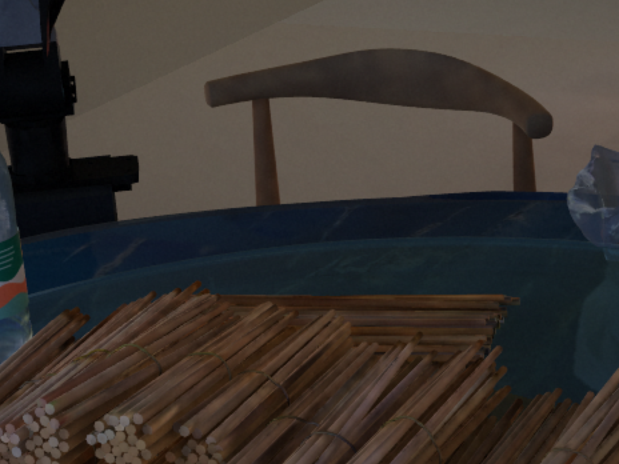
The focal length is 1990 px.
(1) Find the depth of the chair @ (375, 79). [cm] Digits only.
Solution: 258
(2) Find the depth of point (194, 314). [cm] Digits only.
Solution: 134
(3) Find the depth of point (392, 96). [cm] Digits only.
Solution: 258
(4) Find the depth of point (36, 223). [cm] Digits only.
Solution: 201
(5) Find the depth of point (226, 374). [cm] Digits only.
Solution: 127
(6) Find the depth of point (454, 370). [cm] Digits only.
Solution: 128
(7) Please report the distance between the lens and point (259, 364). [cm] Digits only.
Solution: 129
